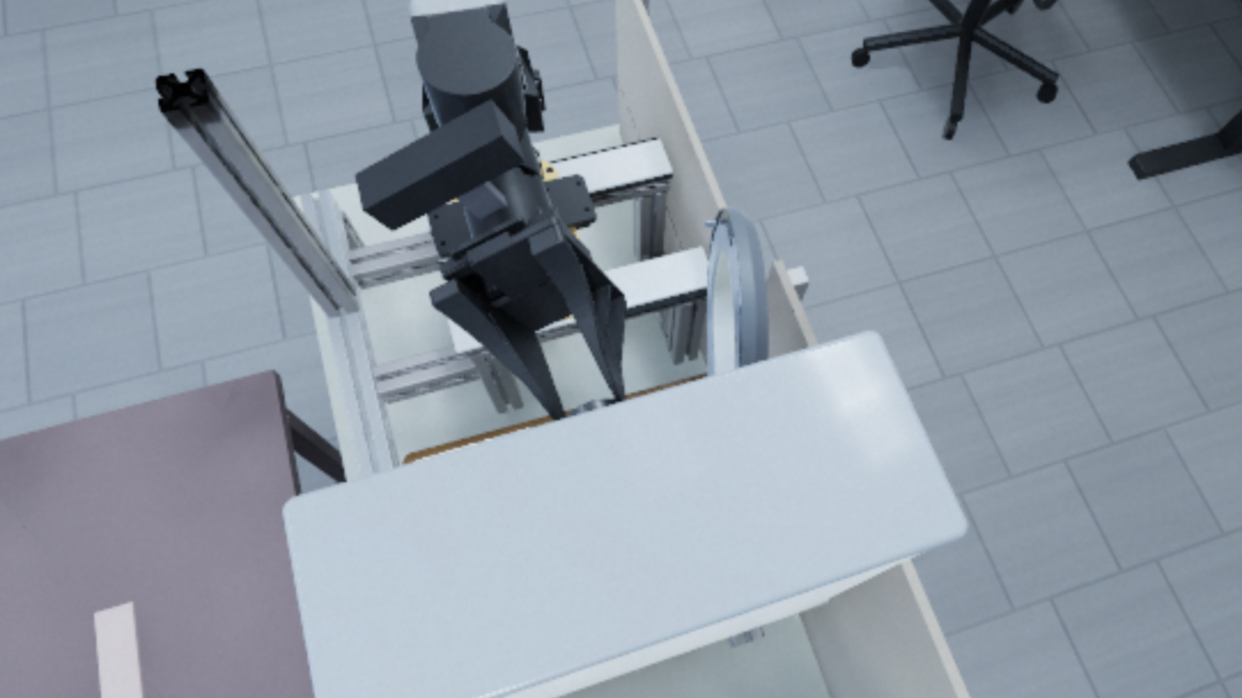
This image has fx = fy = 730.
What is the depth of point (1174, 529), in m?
1.87
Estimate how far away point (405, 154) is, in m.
0.40
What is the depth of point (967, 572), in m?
1.80
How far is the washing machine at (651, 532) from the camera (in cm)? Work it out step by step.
Physical span ≈ 37.5 cm
Endpoints: (303, 634), (934, 451)
Span in pixels = √((934 - 303)² + (634 - 451)²) = 657 px
Depth = focal length · physical span / span in pixels = 730 · 37.5 / 657 = 41.7 cm
